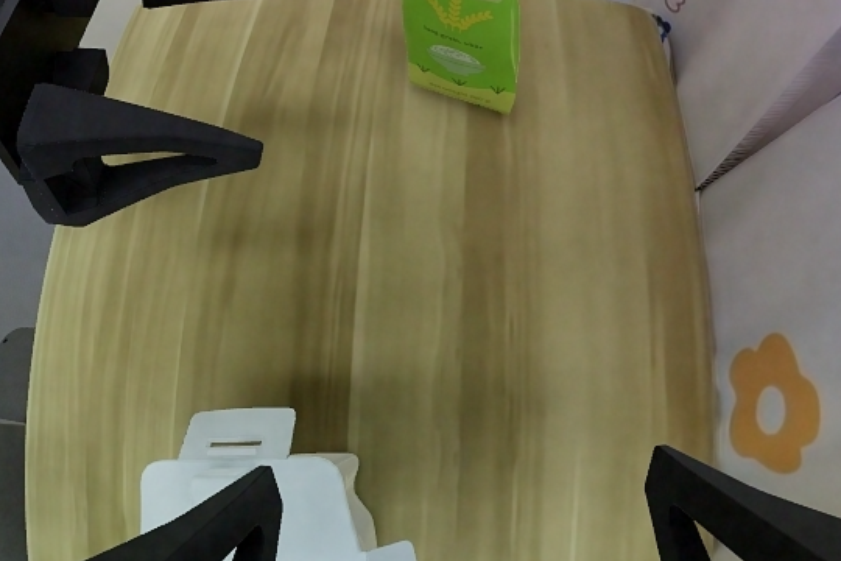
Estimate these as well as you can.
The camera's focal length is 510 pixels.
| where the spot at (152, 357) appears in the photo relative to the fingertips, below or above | Above |
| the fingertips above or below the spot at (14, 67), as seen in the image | Below |
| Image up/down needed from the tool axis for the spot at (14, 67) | Up |
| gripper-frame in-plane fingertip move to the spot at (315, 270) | Left: 103 mm and down: 43 mm |
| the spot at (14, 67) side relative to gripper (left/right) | Left |
